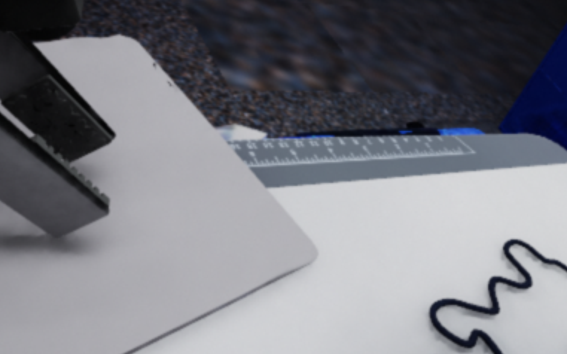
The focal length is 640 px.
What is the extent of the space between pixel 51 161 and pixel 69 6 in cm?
5.4

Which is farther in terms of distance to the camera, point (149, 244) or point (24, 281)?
point (149, 244)

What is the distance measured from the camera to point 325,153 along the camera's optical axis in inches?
13.87

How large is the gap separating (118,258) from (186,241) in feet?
0.098

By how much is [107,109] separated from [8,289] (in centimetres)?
11.0

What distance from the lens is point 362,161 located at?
0.360 meters

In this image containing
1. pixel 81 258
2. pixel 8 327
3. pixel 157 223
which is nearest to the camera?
pixel 8 327

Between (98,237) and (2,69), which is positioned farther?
(98,237)

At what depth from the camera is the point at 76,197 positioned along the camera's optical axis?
222mm

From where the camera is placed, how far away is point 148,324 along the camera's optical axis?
235 millimetres

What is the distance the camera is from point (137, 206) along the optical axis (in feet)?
0.894

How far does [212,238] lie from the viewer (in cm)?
27.5

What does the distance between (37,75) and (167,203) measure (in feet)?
0.253

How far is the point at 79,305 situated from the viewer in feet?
0.757

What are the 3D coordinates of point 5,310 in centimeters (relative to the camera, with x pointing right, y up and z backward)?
(-9.4, -4.5, -22.0)

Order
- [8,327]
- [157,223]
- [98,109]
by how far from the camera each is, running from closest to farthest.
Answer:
1. [8,327]
2. [157,223]
3. [98,109]

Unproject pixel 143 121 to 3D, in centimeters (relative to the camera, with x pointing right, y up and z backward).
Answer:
(-6.8, 2.7, -31.2)

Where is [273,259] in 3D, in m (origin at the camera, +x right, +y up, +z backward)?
(-0.004, -0.036, -0.279)

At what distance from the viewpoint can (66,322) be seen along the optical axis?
0.225m

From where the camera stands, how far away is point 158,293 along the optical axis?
0.246 meters

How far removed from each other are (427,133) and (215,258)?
80.5cm

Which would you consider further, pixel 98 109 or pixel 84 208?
pixel 98 109

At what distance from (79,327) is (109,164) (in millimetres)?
82
